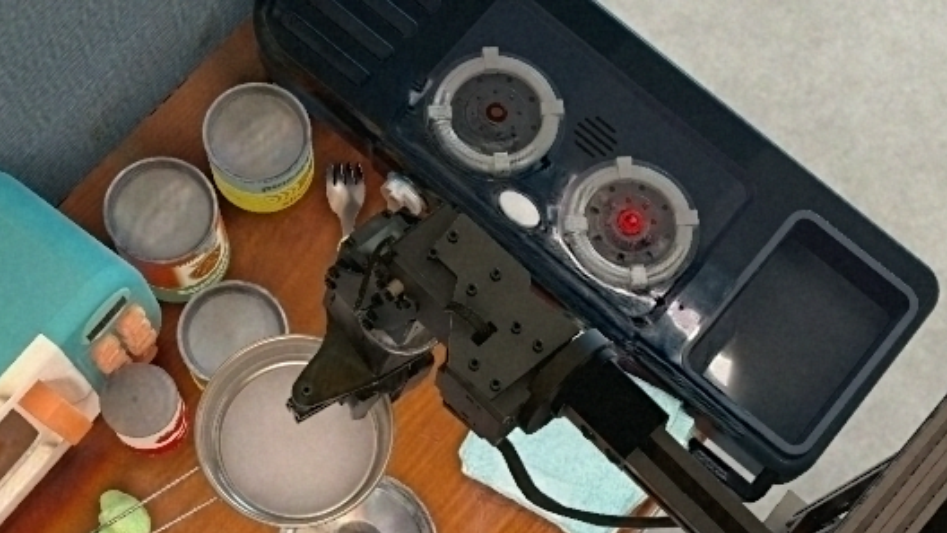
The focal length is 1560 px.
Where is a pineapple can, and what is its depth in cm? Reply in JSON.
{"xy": [246, 122], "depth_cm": 97.5}
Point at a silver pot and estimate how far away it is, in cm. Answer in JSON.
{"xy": [323, 453], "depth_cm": 79.0}
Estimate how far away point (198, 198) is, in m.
0.932
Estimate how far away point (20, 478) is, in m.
0.931
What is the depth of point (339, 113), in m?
0.998
